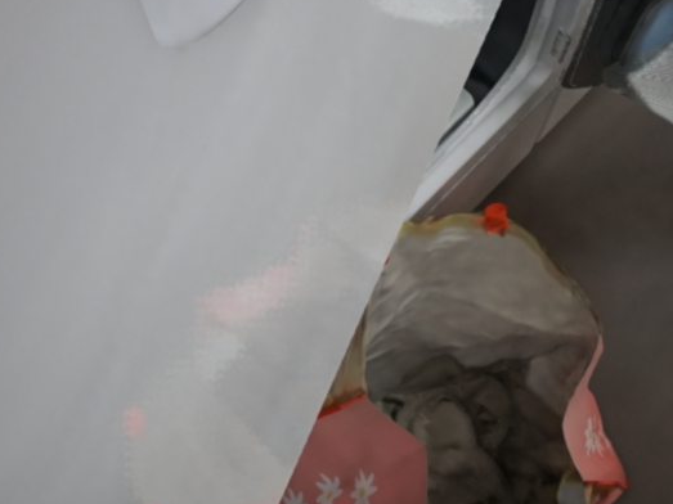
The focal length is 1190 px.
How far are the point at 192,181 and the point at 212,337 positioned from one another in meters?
0.03

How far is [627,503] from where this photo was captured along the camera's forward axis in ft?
5.35

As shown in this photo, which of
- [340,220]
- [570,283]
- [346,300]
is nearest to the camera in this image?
[340,220]

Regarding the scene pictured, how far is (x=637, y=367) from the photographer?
167.5cm

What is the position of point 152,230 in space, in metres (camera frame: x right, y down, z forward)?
(-0.009, -0.001, 0.061)

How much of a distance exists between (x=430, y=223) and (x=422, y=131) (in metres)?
1.14

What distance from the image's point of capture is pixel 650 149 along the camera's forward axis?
1750 mm

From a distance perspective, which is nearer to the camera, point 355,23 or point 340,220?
point 355,23

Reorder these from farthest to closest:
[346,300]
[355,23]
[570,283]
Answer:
[570,283] > [346,300] > [355,23]

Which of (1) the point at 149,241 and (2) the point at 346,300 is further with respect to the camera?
(2) the point at 346,300

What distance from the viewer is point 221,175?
70mm

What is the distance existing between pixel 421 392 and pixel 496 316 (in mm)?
149

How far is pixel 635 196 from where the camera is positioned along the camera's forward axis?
1734 mm

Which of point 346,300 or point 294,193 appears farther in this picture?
point 346,300

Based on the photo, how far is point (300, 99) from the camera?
83mm

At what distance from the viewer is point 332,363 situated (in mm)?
197

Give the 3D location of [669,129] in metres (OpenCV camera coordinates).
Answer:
(0.493, -0.182, 1.757)

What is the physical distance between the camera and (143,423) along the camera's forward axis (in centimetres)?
7.7

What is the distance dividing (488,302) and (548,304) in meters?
0.09

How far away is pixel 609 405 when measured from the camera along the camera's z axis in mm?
1663

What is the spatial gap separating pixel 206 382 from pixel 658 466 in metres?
1.64

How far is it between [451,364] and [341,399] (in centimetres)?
26.0

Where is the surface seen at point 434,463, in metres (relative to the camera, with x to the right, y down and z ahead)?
(0.125, 0.271, 1.524)
